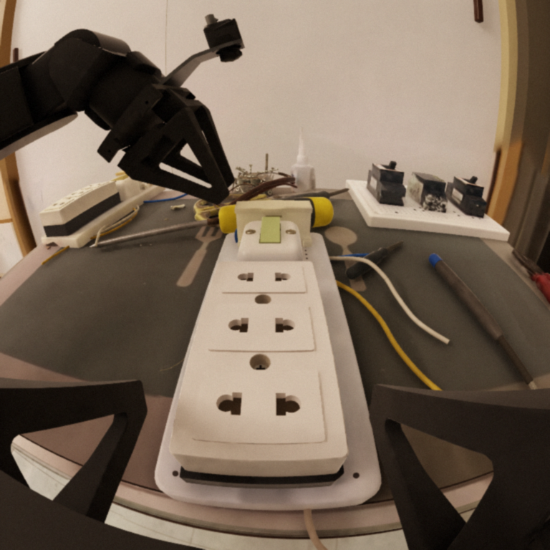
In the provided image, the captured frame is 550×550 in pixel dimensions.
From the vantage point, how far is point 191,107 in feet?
0.601

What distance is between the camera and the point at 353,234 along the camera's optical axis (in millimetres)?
303

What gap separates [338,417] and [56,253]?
1.174ft

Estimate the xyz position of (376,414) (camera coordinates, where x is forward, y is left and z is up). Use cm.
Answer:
(8.1, -3.4, -4.7)

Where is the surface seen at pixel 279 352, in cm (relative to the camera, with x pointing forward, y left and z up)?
(10.7, -0.2, -3.1)

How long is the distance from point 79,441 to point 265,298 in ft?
0.435

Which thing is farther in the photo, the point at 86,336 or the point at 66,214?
the point at 66,214

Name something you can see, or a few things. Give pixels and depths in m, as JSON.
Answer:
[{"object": "white breaker board", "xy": [446, 210], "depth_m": 0.355}, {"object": "yellow grey handled screwdriver", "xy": [227, 226], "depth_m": 0.285}, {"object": "slim blue tipped screwdriver", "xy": [462, 289], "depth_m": 0.197}, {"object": "white power socket board", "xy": [122, 195], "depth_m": 0.382}]

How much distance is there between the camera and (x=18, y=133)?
0.136 metres

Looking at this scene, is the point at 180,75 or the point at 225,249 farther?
the point at 225,249

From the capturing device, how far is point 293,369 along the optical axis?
0.329ft

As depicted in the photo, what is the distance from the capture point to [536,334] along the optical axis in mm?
159

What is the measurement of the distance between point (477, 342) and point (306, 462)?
0.166m

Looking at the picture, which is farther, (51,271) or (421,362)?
(51,271)

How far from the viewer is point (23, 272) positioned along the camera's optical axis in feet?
0.792

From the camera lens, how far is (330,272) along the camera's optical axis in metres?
0.209

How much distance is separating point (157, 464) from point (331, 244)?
248 mm

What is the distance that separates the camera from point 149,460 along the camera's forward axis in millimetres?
103
